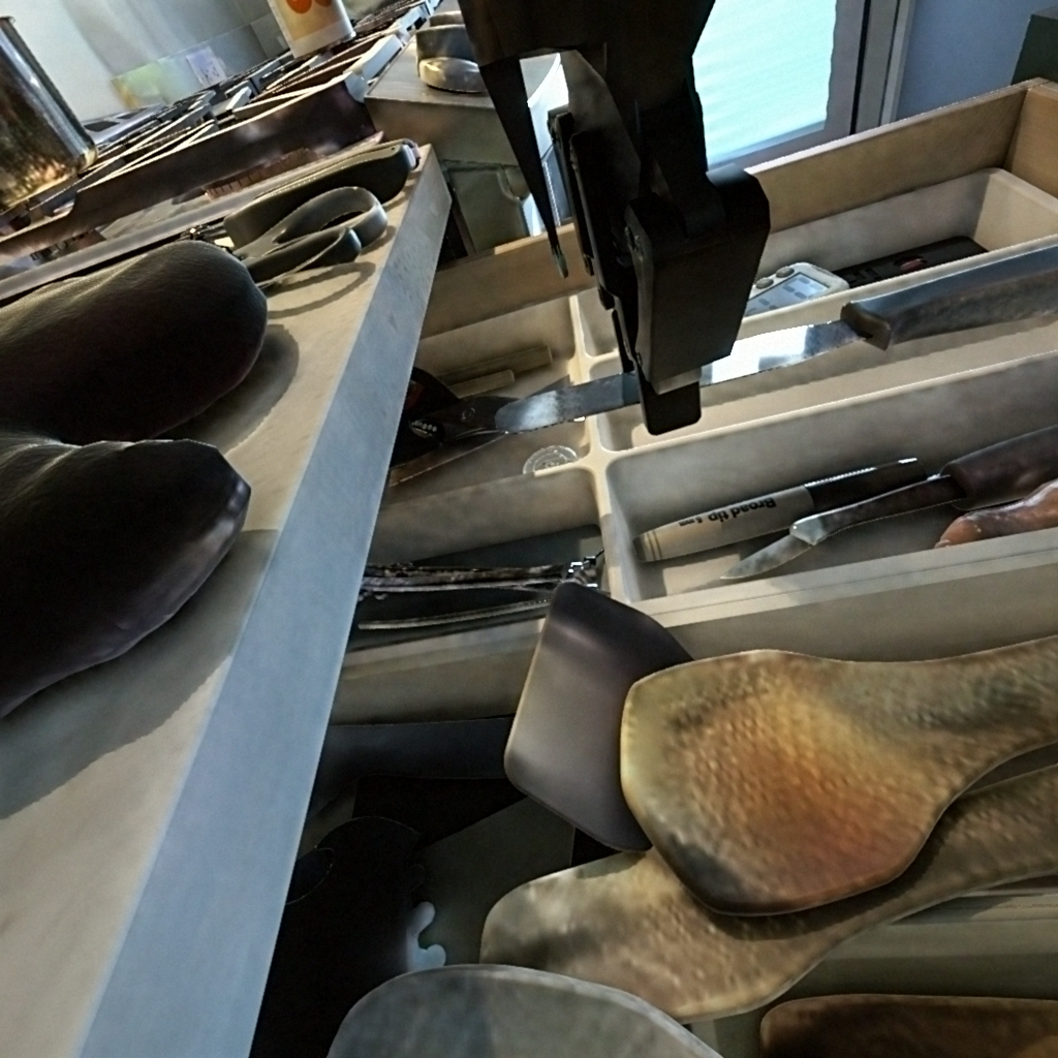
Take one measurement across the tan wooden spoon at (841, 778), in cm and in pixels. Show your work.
Real size: about 9.8 cm
Edges: (623, 789), (987, 771)
Size in pixels = sqrt((987 - 623)^2 + (789 - 771)^2) = 364 px
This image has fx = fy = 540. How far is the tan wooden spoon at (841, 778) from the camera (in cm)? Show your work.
Depth = focal length * real size / size in pixels = 540 * 9.8 / 364 = 14.5 cm
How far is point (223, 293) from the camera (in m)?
0.18
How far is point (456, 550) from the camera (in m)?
0.32
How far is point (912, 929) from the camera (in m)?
0.14
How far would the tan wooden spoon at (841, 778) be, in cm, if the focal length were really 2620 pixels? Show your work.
Depth = focal length * real size / size in pixels = 2620 * 9.8 / 364 = 70.5 cm
